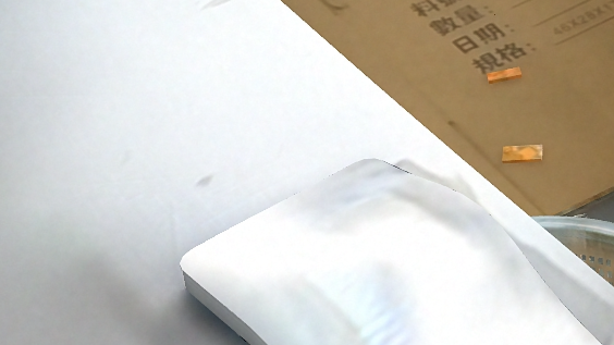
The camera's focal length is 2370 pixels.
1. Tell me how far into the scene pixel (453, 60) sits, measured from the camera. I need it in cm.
180cm
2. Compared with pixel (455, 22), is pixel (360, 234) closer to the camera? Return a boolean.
true
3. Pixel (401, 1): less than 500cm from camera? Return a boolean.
true
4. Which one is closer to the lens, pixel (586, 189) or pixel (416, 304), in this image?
pixel (416, 304)
